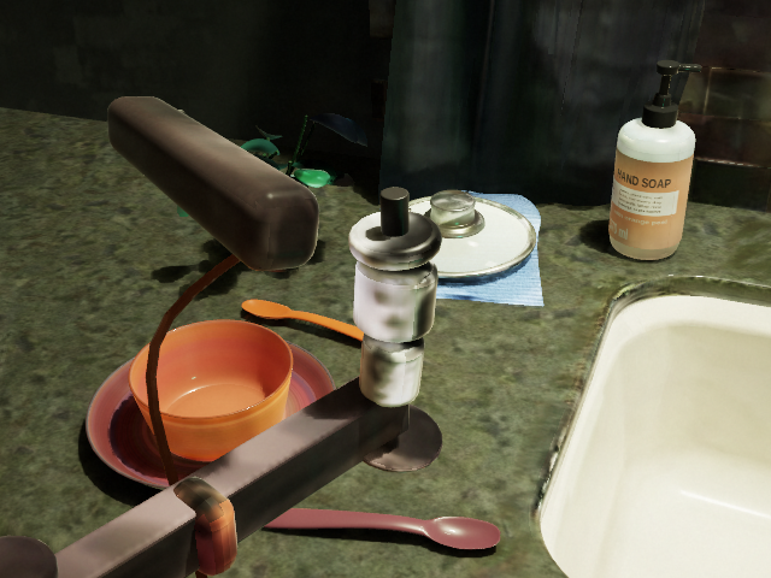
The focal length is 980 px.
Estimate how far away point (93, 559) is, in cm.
36.4
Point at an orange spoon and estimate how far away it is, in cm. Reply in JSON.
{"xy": [272, 307], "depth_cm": 88.0}
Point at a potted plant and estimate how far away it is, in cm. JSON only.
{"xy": [319, 174], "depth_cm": 88.3}
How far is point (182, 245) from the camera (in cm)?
99.8
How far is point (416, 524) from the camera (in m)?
0.636
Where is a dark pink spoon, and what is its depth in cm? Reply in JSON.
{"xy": [482, 531], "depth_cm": 63.8}
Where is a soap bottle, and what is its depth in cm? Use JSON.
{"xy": [658, 235], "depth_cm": 90.5}
